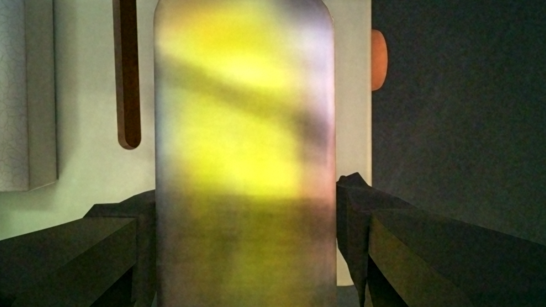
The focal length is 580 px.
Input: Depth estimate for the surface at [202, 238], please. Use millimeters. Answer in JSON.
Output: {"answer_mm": 120}
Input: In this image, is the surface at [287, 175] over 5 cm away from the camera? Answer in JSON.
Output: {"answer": true}
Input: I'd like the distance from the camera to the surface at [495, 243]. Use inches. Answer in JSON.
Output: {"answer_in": 3.5}
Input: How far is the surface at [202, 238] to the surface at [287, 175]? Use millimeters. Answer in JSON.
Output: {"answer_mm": 22}
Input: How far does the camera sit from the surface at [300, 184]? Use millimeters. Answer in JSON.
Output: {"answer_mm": 119}
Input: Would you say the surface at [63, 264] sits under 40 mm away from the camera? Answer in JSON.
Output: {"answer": false}
